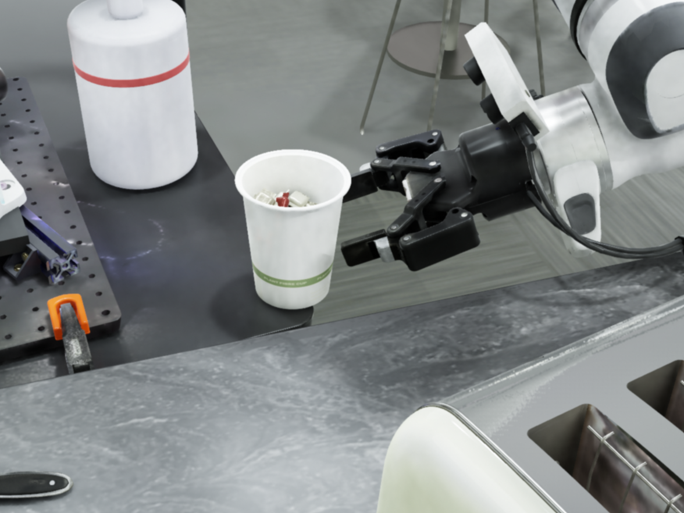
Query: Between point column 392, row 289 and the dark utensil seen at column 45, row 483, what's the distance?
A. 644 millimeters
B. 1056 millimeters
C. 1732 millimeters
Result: C
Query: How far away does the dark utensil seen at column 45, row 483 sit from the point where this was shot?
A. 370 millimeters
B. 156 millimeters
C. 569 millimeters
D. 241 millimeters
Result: C
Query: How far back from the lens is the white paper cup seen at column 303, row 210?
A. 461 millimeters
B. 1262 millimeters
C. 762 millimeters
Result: C
